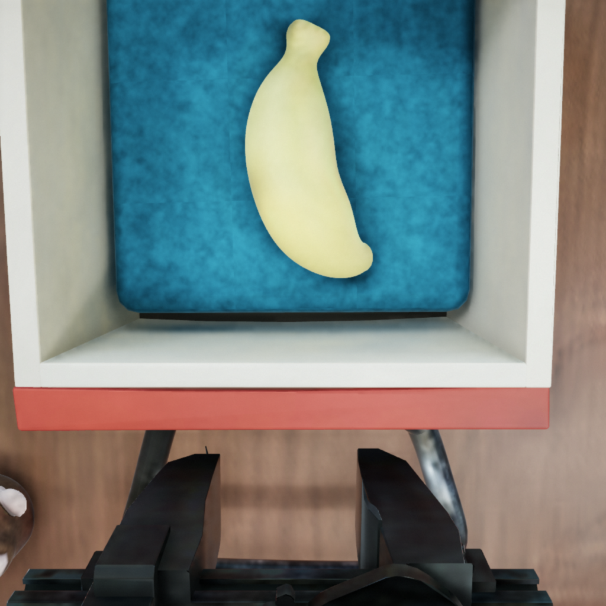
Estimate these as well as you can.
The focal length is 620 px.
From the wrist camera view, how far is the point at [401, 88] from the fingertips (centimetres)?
about 11.0 centimetres

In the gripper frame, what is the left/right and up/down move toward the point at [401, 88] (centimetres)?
right by 3.0 centimetres, then up by 10.1 centimetres

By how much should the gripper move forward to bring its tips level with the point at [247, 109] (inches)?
about 1.1 inches

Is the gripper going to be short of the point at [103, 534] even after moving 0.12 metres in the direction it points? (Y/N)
N

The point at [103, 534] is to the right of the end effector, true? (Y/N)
N

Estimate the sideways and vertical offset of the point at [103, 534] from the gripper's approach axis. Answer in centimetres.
left by 6.8 centimetres, then down by 4.9 centimetres

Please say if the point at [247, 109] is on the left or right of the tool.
left

